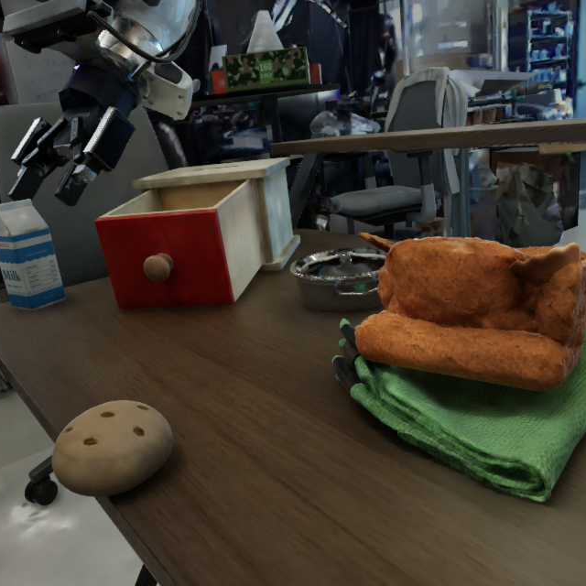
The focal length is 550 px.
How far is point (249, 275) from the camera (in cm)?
55.1
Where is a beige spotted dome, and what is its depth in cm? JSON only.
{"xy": [117, 451], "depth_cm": 24.2}
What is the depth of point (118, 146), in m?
0.56
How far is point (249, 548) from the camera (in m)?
0.21
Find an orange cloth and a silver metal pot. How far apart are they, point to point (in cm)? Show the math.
Orange cloth: pixel (441, 290), depth: about 25.5 cm
Silver metal pot: pixel (362, 298), depth: about 44.7 cm
Gap across the image: about 1.9 cm
Depth gap = 44.7 - 25.5 = 19.2 cm
Total distance = sqrt(gap across the image^2 + depth gap^2) = sqrt(1.9^2 + 19.2^2) = 19.3 cm
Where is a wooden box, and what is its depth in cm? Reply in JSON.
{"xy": [217, 208], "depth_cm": 47.4}
